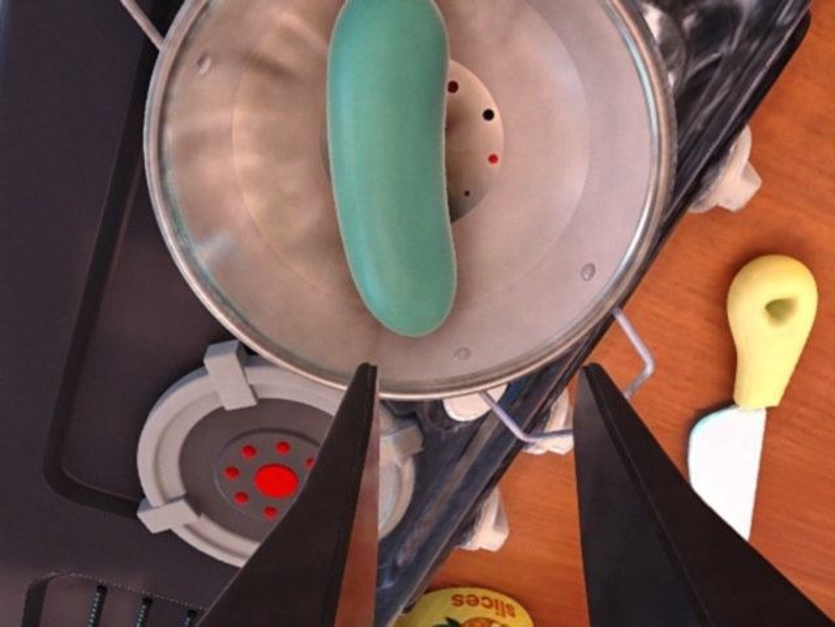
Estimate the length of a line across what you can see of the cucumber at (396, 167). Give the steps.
Real size ≈ 2.2 cm
Edges: (330, 170), (444, 166)
Apparent size = √((444 − 330)² + (170 − 166)²) = 114 px
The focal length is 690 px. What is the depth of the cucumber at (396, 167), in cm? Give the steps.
Distance = focal length × real size ÷ apparent size = 690 × 2.2 ÷ 114 = 13.3 cm
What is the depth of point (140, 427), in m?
0.203
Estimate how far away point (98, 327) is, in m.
0.185
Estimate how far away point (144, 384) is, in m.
0.195
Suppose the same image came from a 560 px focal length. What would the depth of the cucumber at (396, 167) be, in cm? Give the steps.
Distance = focal length × real size ÷ apparent size = 560 × 2.2 ÷ 114 = 10.8 cm
